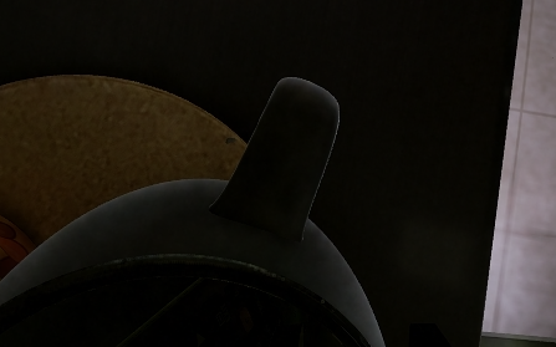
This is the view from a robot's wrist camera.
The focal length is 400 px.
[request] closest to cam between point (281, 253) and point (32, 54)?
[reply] Point (281, 253).
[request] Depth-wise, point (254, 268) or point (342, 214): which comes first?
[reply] Point (254, 268).
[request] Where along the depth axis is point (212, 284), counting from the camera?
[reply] 4.6 inches.
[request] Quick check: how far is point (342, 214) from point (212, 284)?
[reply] 3.6 inches.
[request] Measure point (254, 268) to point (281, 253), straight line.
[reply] 0.4 inches.
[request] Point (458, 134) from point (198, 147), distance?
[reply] 5.0 inches.
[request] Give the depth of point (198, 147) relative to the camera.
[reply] 6.9 inches.
